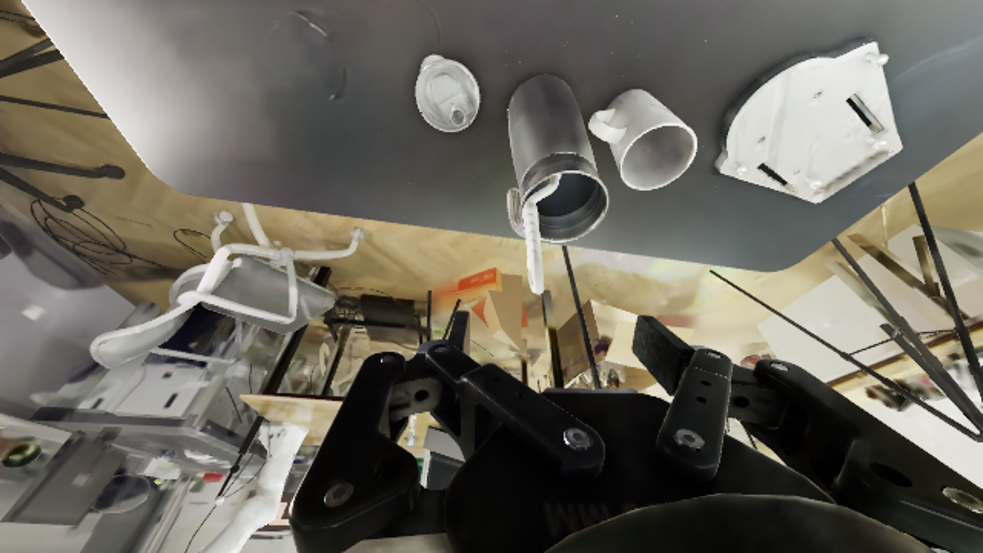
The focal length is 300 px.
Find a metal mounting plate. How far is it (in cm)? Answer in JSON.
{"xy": [828, 152], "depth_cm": 46.0}
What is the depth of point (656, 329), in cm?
13.7
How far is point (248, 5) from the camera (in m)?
0.35
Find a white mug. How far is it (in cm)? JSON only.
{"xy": [648, 155], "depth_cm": 42.2}
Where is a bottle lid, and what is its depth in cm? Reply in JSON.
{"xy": [443, 94], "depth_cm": 41.3}
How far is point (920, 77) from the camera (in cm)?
40.2
